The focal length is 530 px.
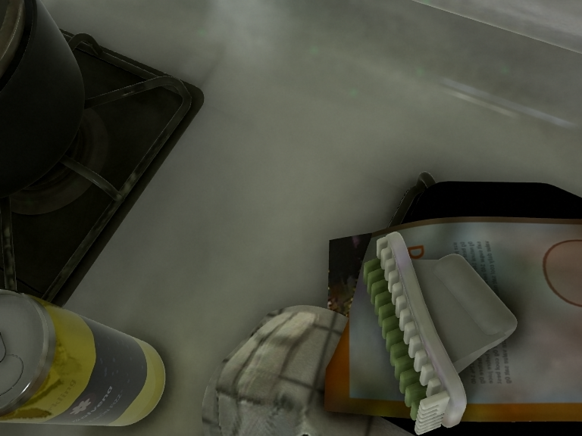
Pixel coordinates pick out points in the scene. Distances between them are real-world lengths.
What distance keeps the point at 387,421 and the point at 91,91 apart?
37.3 cm

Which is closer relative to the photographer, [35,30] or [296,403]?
[296,403]

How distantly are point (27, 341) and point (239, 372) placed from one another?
115 millimetres

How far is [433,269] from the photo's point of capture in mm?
276

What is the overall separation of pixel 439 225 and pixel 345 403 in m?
0.114

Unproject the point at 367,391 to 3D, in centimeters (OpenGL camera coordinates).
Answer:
(4.1, -9.4, -28.9)

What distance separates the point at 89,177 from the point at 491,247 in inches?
10.86

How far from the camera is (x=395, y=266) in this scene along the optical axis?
286mm

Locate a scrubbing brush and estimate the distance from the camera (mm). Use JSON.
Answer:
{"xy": [435, 341], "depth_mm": 257}

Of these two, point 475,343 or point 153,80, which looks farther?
point 153,80

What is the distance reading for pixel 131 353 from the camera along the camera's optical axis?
30.7 cm

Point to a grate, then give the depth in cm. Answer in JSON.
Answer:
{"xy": [186, 99], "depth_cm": 43.5}

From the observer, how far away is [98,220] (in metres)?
0.404

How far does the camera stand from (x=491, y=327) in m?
0.254

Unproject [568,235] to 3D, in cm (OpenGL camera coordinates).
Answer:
(14.7, -0.9, -28.3)

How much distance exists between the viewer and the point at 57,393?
0.237 m

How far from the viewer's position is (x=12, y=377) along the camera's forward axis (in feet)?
0.735

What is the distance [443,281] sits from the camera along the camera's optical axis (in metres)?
0.271
